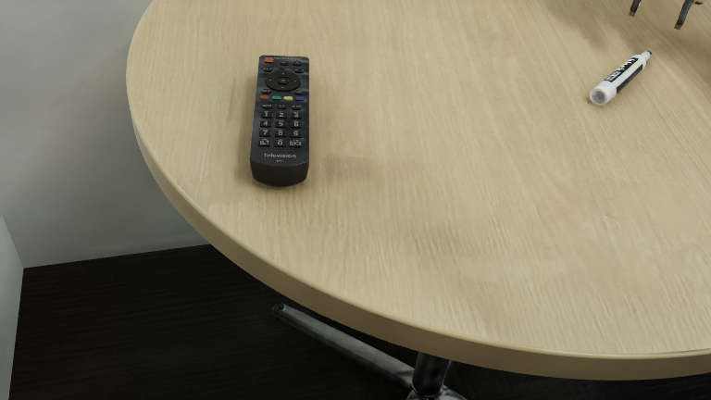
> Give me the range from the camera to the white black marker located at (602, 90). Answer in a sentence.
By my estimate, the white black marker located at (602, 90) is 665 millimeters from the camera.
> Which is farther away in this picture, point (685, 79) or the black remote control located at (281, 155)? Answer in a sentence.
Of point (685, 79) and the black remote control located at (281, 155), the one sitting further away is point (685, 79).
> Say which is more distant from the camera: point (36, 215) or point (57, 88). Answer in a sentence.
Measured from the camera, the farther of point (36, 215) and point (57, 88) is point (36, 215).
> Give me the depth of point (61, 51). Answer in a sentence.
The depth of point (61, 51) is 1062 millimeters.
